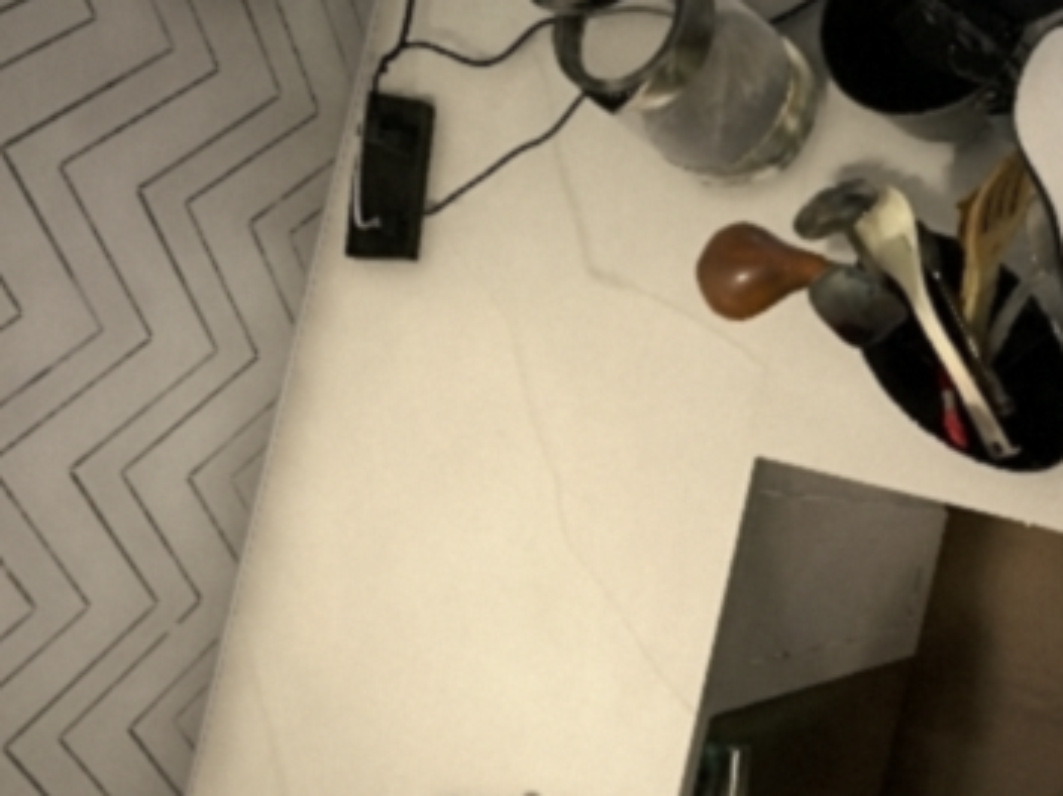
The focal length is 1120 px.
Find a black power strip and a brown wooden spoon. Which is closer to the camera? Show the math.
Black power strip: pixel (374, 225), depth ≈ 130.6 cm
Brown wooden spoon: pixel (752, 270), depth ≈ 83.7 cm
Depths: 83.7 < 130.6
Closer to the camera: brown wooden spoon
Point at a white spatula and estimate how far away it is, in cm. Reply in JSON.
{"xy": [904, 264], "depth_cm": 83.4}
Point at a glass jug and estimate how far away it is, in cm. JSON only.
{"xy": [688, 110], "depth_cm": 92.3}
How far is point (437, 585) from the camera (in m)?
1.22
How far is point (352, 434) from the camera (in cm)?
131.5
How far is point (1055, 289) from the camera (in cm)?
91.6
